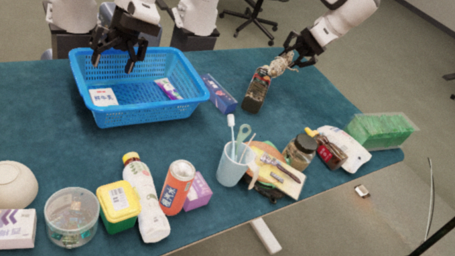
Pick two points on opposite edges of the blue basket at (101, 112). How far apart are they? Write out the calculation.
Actual size ≈ 35.0 cm
Edges: (78, 89), (198, 74)
Apparent size = √((198 - 78)² + (89 - 74)²) = 121 px
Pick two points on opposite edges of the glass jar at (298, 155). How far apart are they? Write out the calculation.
Actual size ≈ 8.1 cm
Edges: (285, 146), (309, 163)
Apparent size = √((309 - 285)² + (163 - 146)²) = 29 px
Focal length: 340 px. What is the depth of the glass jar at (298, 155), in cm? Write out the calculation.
Distance = focal length × actual size / apparent size = 340 × 8.1 / 29 = 95.0 cm
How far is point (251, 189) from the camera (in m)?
0.900
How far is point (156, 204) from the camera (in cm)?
72.5
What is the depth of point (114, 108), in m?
0.819
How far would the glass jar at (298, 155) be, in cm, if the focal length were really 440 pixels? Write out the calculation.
Distance = focal length × actual size / apparent size = 440 × 8.1 / 29 = 122.9 cm
